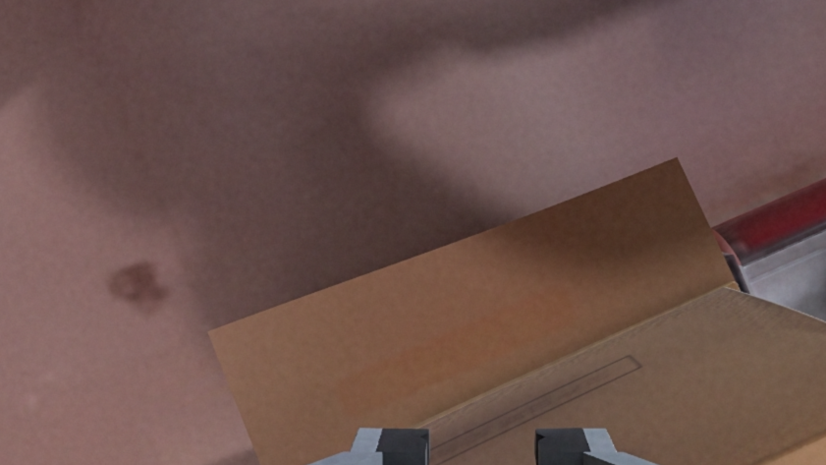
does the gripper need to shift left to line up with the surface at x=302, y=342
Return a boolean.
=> true
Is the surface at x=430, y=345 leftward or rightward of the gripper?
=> It's left for the surface at x=430, y=345.
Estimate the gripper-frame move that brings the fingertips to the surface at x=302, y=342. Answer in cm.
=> Measured from the fingertips in the gripper's own frame, the surface at x=302, y=342 lies 9.1 cm left, 4.1 cm down and 28.0 cm forward.
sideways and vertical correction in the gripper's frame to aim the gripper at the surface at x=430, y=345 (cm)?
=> The gripper should go 2.5 cm left and 4.3 cm down.
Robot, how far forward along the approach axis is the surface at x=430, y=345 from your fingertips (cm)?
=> 28.1 cm from the fingertips.
